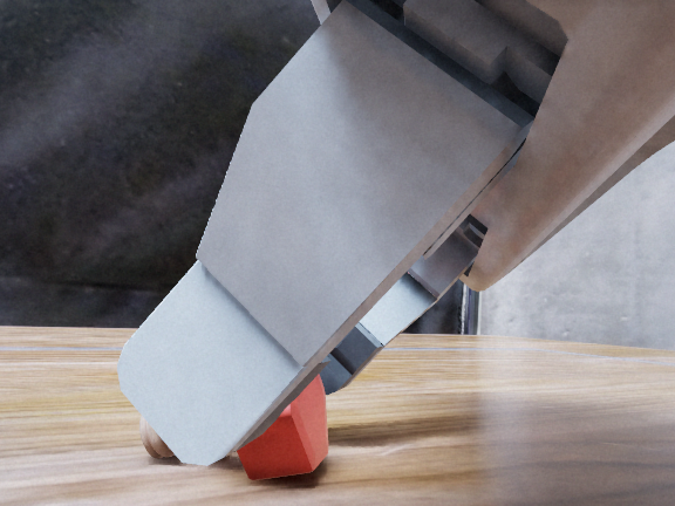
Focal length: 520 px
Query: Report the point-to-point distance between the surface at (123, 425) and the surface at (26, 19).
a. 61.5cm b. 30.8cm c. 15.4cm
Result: a.
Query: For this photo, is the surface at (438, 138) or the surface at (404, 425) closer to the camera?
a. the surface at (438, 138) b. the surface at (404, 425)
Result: a.
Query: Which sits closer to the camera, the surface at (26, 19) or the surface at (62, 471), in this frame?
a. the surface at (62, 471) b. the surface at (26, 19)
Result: a.
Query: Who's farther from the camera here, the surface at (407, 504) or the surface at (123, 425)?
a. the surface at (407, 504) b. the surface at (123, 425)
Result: b.
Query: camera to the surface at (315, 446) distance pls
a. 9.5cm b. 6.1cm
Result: a.
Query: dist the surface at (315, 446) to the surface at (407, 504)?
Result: 1.9cm
